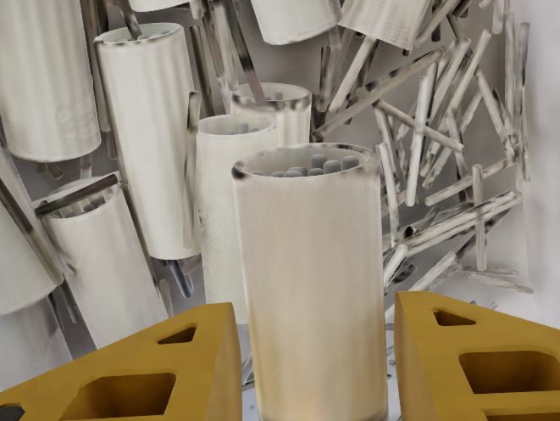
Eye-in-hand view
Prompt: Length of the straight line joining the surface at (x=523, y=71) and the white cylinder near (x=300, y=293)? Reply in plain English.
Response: As the crow flies, the surface at (x=523, y=71) to the white cylinder near (x=300, y=293) is 134 mm.

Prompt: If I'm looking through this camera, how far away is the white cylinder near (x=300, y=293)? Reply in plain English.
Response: As far as I can tell, the white cylinder near (x=300, y=293) is 84 mm from the camera.

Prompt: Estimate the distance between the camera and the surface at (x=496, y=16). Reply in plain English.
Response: The range from the camera to the surface at (x=496, y=16) is 186 mm.

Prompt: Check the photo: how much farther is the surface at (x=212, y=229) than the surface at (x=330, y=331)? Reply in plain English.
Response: The extra depth of the surface at (x=212, y=229) over the surface at (x=330, y=331) is 62 mm.

